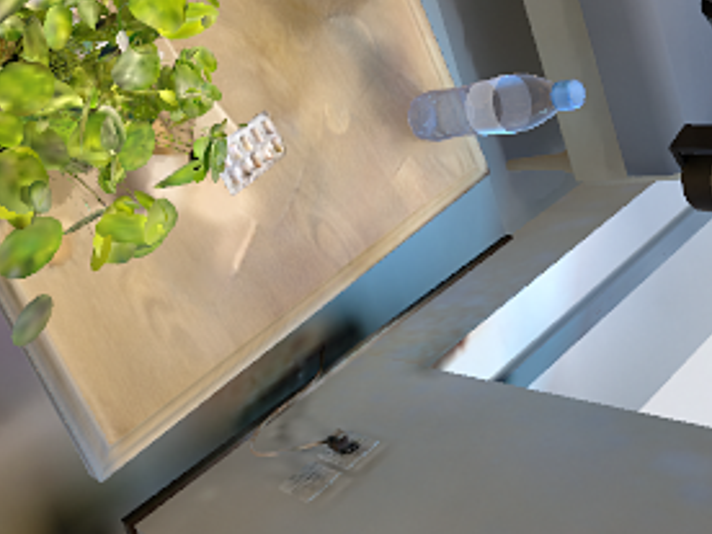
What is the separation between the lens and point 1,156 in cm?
44.8

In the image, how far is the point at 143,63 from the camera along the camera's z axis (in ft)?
1.792

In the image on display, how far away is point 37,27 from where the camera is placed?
0.546 meters

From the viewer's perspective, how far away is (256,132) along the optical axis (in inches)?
33.88

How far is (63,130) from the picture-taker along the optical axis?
1.789 ft

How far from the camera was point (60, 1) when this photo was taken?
507mm

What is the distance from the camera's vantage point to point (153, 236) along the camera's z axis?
525 mm

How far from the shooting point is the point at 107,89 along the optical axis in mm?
603
